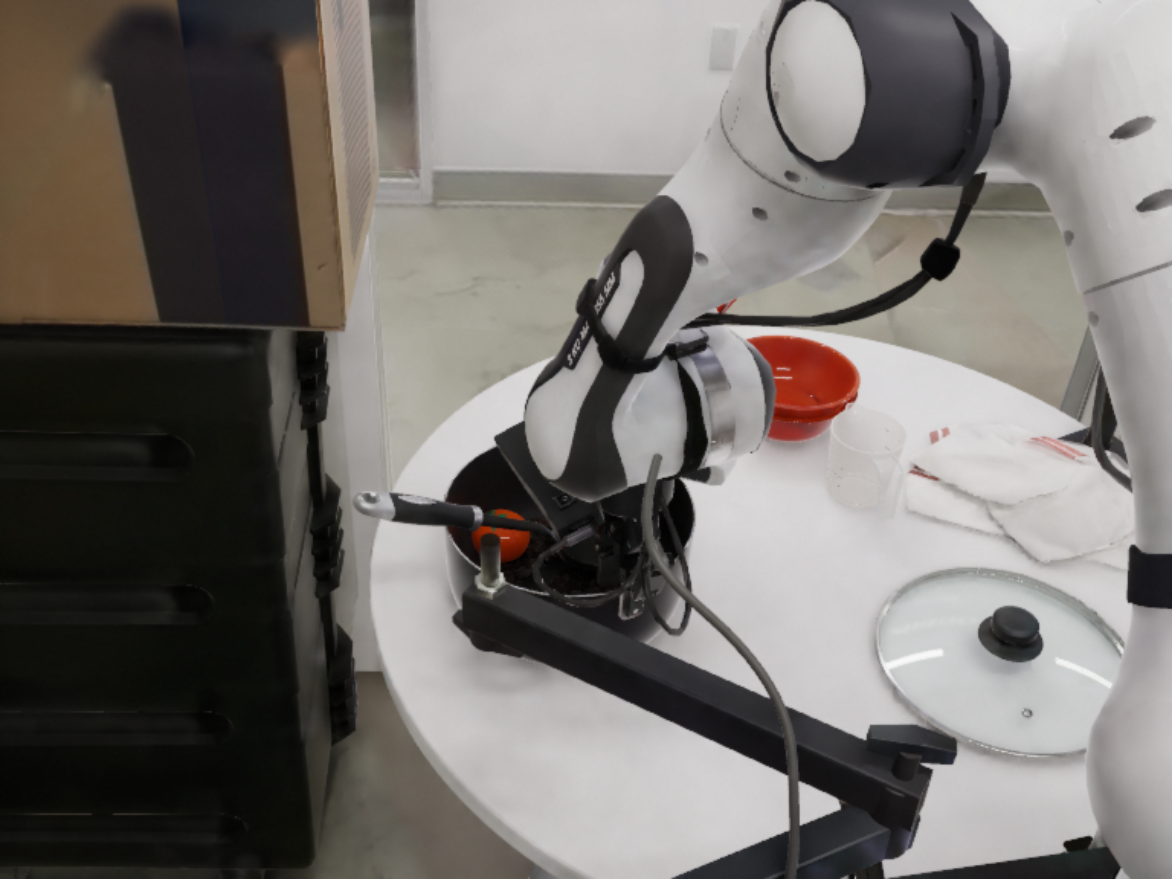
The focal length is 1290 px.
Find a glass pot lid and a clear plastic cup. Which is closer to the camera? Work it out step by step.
Glass pot lid: at (1014, 631), depth: about 120.7 cm
Clear plastic cup: at (876, 449), depth: about 145.2 cm
Depths: 120.7 < 145.2
Closer to the camera: glass pot lid
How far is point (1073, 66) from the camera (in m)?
0.503
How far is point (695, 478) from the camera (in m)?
1.022
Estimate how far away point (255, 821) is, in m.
1.707
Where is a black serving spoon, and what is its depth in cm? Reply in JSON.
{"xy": [426, 515], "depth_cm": 117.9}
